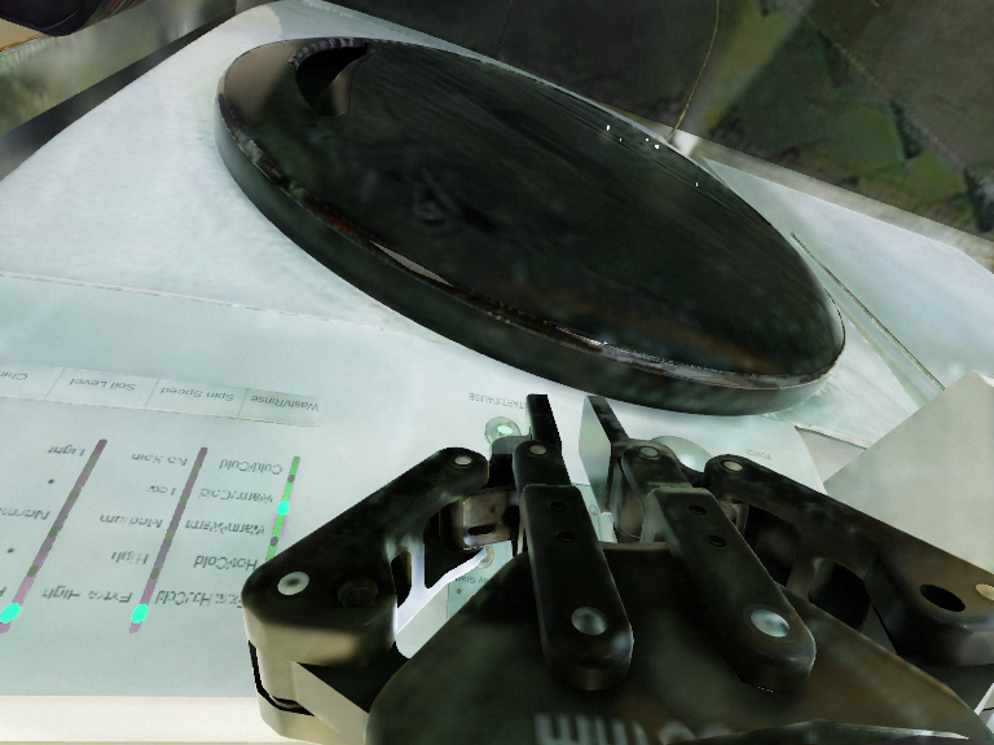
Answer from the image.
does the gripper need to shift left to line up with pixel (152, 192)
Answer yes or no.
yes
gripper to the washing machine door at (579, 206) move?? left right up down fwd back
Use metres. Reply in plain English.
The hand-frame displacement from the fingertips to the washing machine door at (579, 206) is 0.04 m to the right, 0.06 m up and 0.20 m forward.
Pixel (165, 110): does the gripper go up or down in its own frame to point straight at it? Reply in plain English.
In the end effector's frame, the vertical direction toward pixel (165, 110) is up.
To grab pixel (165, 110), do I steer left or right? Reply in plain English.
To bring the tool in line with pixel (165, 110), nudge it left.
